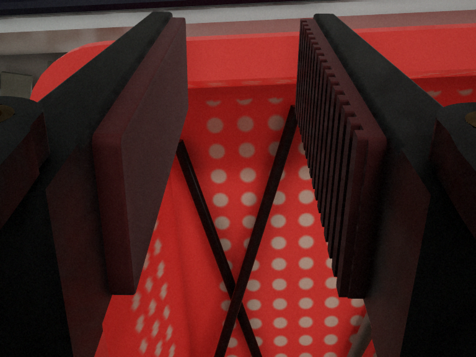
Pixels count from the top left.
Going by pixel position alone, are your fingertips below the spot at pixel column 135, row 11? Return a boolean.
True.

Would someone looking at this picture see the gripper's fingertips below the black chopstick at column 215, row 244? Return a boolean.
False.

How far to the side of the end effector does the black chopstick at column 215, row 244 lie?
Left 1.3 centimeters.

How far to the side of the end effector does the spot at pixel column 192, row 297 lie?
Left 2.6 centimeters.

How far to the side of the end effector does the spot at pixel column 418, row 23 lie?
Right 6.5 centimeters.

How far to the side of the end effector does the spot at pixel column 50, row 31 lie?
Left 6.8 centimeters.

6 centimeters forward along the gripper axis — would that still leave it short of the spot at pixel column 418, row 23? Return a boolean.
True

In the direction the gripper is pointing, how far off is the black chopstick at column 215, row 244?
10.0 centimeters.

